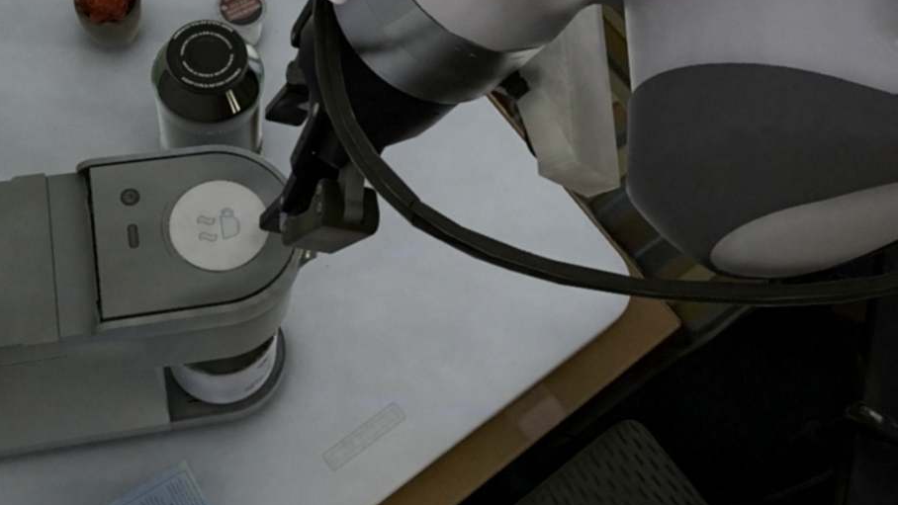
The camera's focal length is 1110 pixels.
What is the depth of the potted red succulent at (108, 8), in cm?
99.2
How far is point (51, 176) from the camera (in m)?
0.701
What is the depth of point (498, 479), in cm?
163.3
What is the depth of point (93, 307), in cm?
67.0
